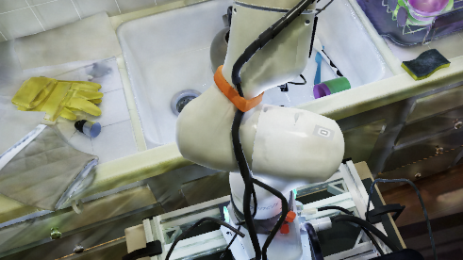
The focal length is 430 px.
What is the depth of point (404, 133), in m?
1.424
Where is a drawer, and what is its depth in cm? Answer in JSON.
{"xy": [460, 95], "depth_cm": 133.2}
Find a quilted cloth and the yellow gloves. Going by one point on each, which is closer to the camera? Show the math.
Quilted cloth: pixel (49, 178), depth ≈ 102.5 cm
Yellow gloves: pixel (41, 92), depth ≈ 114.9 cm
Comparison: 102.5 < 114.9
Closer: quilted cloth
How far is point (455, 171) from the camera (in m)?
2.094
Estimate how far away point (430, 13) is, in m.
1.153
